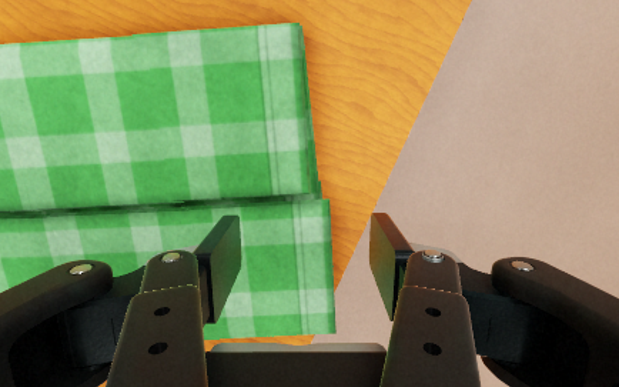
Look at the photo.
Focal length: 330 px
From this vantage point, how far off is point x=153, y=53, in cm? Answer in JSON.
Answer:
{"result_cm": 14.4}
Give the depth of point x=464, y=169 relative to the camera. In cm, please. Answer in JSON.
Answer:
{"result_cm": 26.5}
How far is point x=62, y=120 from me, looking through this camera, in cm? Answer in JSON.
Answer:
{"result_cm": 15.1}
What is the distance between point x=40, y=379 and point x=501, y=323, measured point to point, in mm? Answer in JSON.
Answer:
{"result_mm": 102}
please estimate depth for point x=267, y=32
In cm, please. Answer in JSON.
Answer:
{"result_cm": 14.2}
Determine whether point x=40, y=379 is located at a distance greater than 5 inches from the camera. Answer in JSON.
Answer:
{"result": false}
